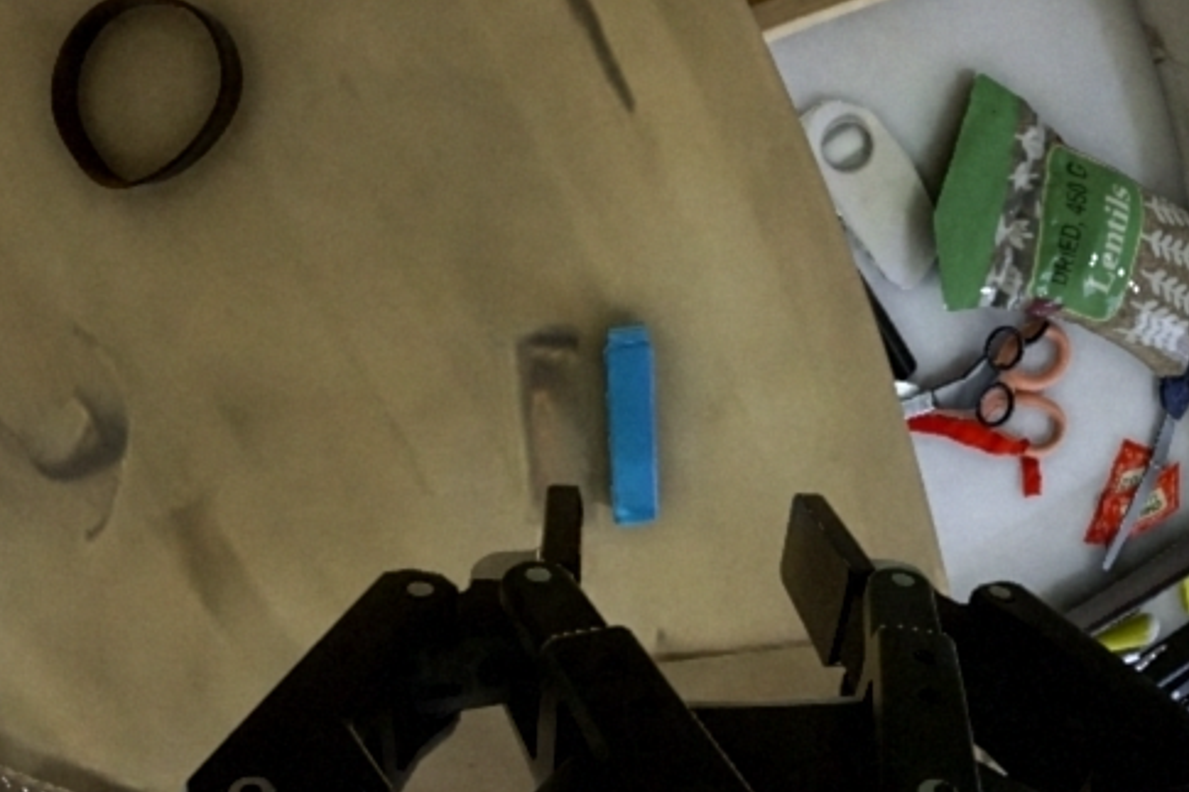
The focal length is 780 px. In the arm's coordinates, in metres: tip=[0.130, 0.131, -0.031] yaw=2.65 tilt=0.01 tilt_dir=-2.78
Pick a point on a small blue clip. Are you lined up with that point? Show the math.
Small blue clip: pixel (631, 467)
Where the gripper would land: (653, 442)
Error right in the image ≈ -0.008 m
Error up in the image ≈ -0.003 m
Image right, in the arm's axes = (cos(yaw), sin(yaw)) = (cos(2.65), sin(2.65)) = (-0.882, 0.472)
Image up, in the arm's axes = (-sin(yaw), cos(yaw)) = (-0.472, -0.882)
Move = error right · image right + error up · image up = -0.008 · (-0.882, 0.472) + (-0.003) · (-0.472, -0.882) = (0.008, -0.001) m
Target = tip + move = (0.130, 0.131) + (0.008, -0.001) = (0.138, 0.130) m
Distance to move = √(0.008² + (-0.001)²) = 0.008 m
Lined up (within 0.02 m)? 0.008 < 0.02, so yes
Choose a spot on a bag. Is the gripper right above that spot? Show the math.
Bag: pixel (1038, 231)
Where the gripper would land: (653, 442)
Error right in the image ≈ 0.229 m
Error up in the image ≈ 0.074 m
Image right, in the arm's axes = (cos(yaw), sin(yaw)) = (cos(2.65), sin(2.65)) = (-0.882, 0.472)
Image up, in the arm's axes = (-sin(yaw), cos(yaw)) = (-0.472, -0.882)
Move = error right · image right + error up · image up = 0.229 · (-0.882, 0.472) + 0.074 · (-0.472, -0.882) = (-0.237, 0.043) m
Target = tip + move = (0.130, 0.131) + (-0.237, 0.043) = (-0.107, 0.174) m
Distance to move = √((-0.237)² + 0.043²) = 0.241 m
Lined up (within 0.02 m)? 0.241 ≥ 0.02, so no
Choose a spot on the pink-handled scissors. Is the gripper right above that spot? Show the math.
Pink-handled scissors: pixel (964, 435)
Where the gripper would land: (653, 442)
Error right in the image ≈ 0.213 m
Error up in the image ≈ -0.049 m
Image right, in the arm's axes = (cos(yaw), sin(yaw)) = (cos(2.65), sin(2.65)) = (-0.882, 0.472)
Image up, in the arm's axes = (-sin(yaw), cos(yaw)) = (-0.472, -0.882)
Move = error right · image right + error up · image up = 0.213 · (-0.882, 0.472) + (-0.049) · (-0.472, -0.882) = (-0.165, 0.144) m
Target = tip + move = (0.130, 0.131) + (-0.165, 0.144) = (-0.035, 0.275) m
Distance to move = √((-0.165)² + 0.144²) = 0.219 m
Lined up (within 0.02 m)? 0.219 ≥ 0.02, so no
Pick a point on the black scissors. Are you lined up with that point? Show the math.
Black scissors: pixel (967, 386)
Where the gripper would land: (653, 442)
Error right in the image ≈ 0.208 m
Error up in the image ≈ -0.020 m, after correcting for the viewing angle (in raw pixels, the point is above the landing spot)
Image right, in the arm's axes = (cos(yaw), sin(yaw)) = (cos(2.65), sin(2.65)) = (-0.882, 0.472)
Image up, in the arm's axes = (-sin(yaw), cos(yaw)) = (-0.472, -0.882)
Move = error right · image right + error up · image up = 0.208 · (-0.882, 0.472) + (-0.020) · (-0.472, -0.882) = (-0.174, 0.116) m
Target = tip + move = (0.130, 0.131) + (-0.174, 0.116) = (-0.044, 0.247) m
Distance to move = √((-0.174)² + 0.116²) = 0.209 m
Lined up (within 0.02 m)? 0.209 ≥ 0.02, so no
